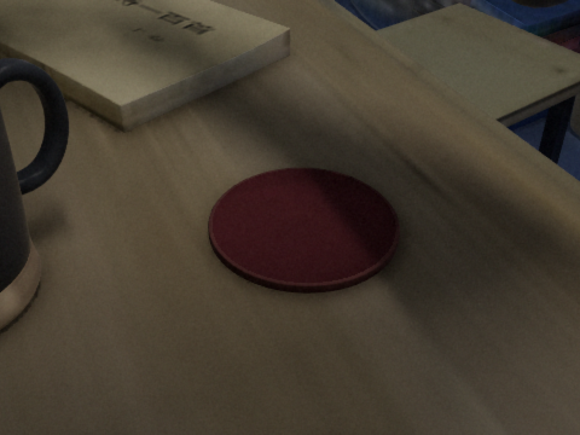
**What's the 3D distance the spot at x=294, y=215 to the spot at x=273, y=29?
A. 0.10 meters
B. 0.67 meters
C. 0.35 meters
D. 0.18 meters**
D. 0.18 meters

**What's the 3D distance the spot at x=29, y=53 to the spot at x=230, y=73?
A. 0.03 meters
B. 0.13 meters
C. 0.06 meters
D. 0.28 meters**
B. 0.13 meters

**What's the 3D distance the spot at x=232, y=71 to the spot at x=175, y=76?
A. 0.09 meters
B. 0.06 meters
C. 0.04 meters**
C. 0.04 meters

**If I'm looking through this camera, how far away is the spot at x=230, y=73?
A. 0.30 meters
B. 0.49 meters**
B. 0.49 meters

